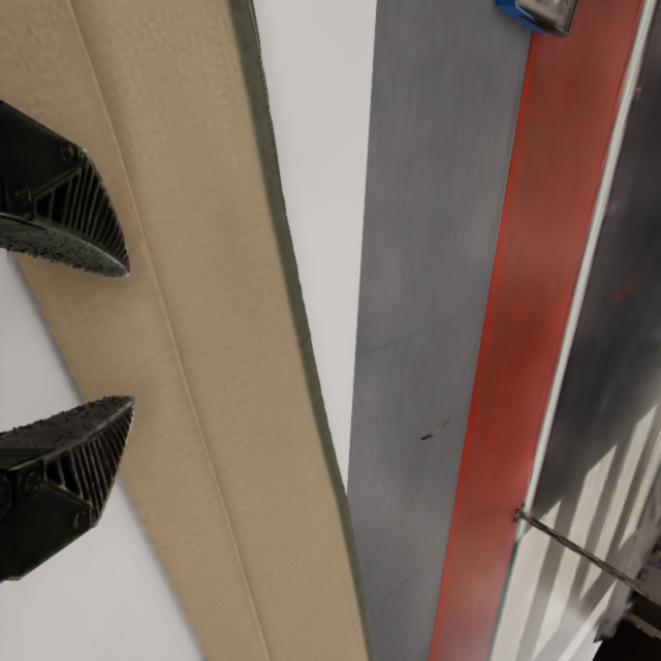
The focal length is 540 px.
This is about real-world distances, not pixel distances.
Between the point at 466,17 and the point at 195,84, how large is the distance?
1535 millimetres

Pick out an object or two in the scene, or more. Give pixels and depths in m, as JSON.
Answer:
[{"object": "grey tray", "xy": [536, 10], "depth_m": 1.561}]

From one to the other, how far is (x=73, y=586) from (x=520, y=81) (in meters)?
1.907

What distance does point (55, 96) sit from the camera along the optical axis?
182 millimetres

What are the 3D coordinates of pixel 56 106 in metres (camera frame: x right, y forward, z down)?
(-0.093, 0.183, -0.076)

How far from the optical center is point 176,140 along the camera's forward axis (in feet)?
0.719

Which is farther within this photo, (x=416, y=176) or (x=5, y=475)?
(x=416, y=176)

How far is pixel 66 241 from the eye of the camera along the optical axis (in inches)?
5.88

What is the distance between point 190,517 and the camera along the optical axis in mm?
292

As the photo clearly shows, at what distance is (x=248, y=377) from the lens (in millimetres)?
291

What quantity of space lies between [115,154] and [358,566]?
1.220ft

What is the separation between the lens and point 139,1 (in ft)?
0.633

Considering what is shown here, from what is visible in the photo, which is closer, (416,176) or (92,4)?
(92,4)

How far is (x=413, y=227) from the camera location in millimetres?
1636

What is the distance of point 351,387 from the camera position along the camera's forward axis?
362 mm

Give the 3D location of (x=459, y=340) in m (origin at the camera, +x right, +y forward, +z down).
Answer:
(0.487, 2.054, 0.037)

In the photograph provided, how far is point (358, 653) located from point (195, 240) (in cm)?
43.9

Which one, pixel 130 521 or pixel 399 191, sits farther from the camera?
pixel 399 191
